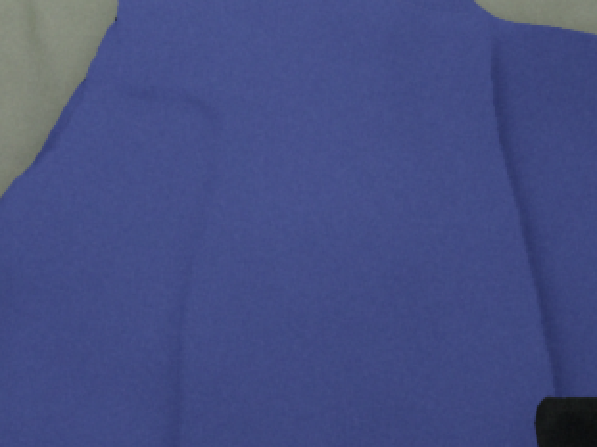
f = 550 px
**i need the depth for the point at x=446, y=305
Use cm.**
Looks like 16.7 centimeters.

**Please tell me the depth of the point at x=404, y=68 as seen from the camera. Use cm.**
Roughly 23.3 centimeters.

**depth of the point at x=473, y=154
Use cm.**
The depth is 20.7 centimeters.

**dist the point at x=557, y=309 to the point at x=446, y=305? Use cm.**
I get 3.8 centimeters.

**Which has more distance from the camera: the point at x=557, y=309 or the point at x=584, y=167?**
The point at x=584, y=167, I'd say.

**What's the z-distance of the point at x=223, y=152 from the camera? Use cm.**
That's 19.5 centimeters.

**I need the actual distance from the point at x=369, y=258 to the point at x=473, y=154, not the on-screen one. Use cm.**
Looks like 6.5 centimeters.

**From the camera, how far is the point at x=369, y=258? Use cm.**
17.3 centimeters or so.

